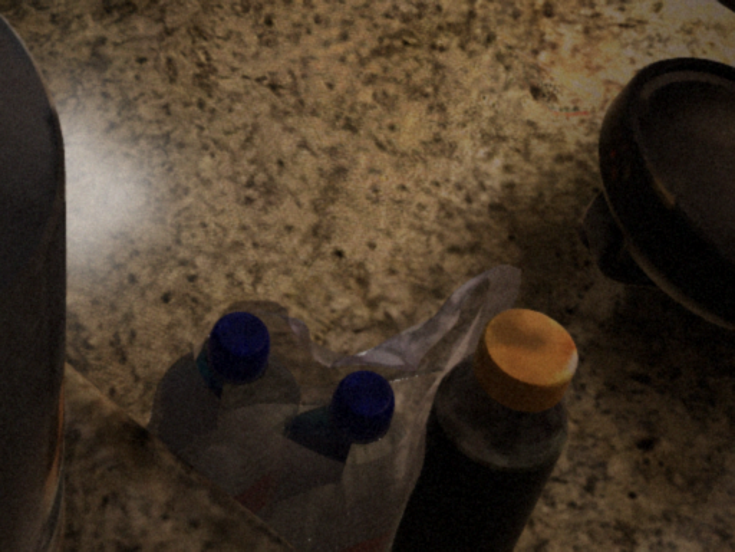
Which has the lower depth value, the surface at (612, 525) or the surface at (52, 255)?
surface at (52, 255)
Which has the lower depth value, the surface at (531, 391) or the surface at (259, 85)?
surface at (531, 391)
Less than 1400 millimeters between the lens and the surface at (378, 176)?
yes
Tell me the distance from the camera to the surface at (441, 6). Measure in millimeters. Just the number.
1226
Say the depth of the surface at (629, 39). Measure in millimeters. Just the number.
1237
